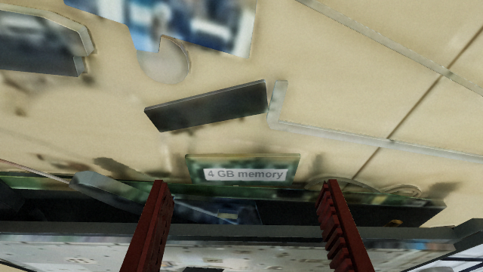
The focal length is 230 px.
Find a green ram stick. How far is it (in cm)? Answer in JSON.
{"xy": [238, 165], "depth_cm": 14.3}
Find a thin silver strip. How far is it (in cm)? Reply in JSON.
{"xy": [314, 131], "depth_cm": 12.4}
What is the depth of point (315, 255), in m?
0.175
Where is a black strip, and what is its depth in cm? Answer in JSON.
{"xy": [204, 110], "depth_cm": 11.3}
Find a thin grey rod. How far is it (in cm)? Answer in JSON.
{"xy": [358, 26], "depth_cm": 8.6}
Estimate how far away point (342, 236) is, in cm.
9.8
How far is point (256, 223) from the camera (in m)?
0.183
